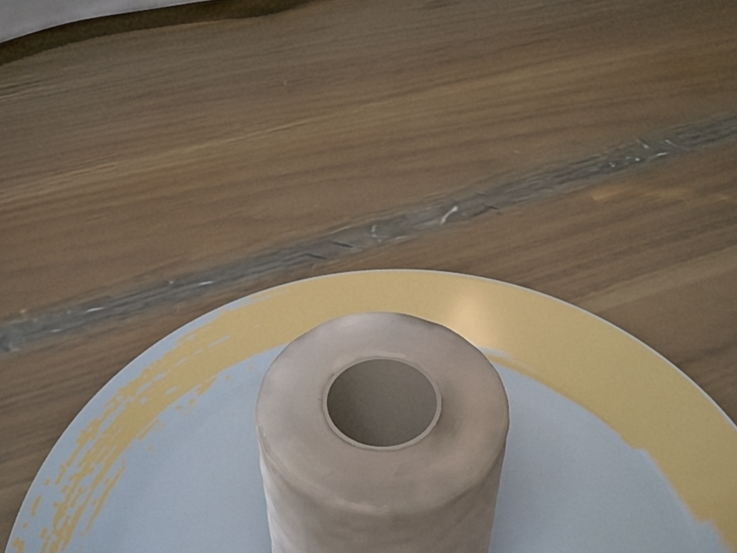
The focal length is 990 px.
The z-distance from the camera to the tan roll at (359,400) is 302 millimeters.
Measured from the camera, the farther of the spot at pixel (432,198) and the spot at pixel (548,59) is the spot at pixel (548,59).
Looking through the camera, the spot at pixel (631,370) is about 384 millimeters away.
Seen from the camera, the spot at pixel (237,258) lies at a depth of 448 millimeters.
The distance from the spot at pixel (631,370) to the tan roll at (359,400) is 133 millimeters.
